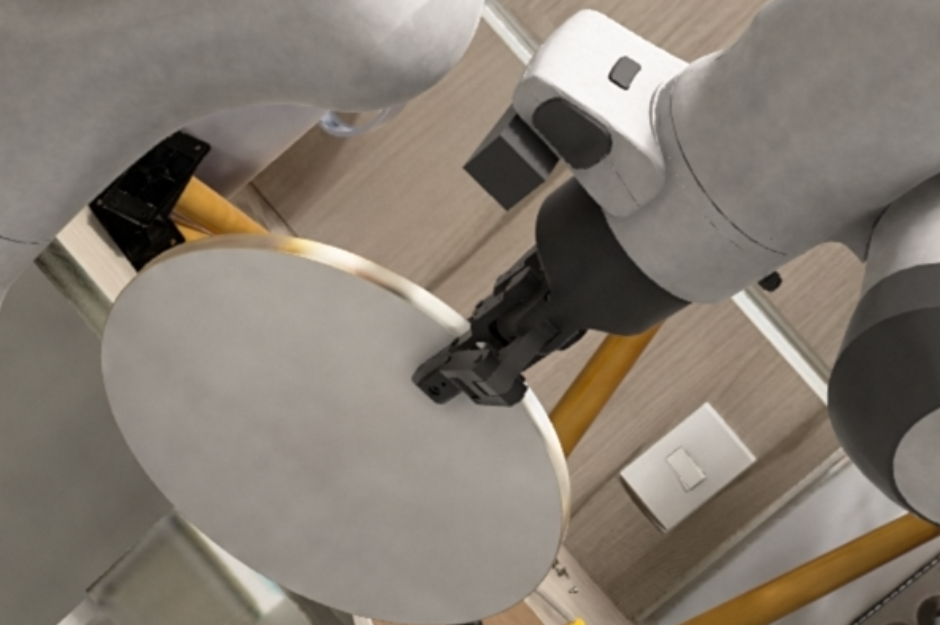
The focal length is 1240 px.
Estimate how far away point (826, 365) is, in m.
1.27
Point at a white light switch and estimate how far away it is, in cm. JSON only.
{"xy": [651, 475], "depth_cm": 129.4}
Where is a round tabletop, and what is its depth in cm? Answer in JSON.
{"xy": [294, 384], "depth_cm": 66.3}
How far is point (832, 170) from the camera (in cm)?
43.6
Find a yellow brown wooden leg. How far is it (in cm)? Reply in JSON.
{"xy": [899, 536], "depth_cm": 90.8}
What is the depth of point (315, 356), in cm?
64.4
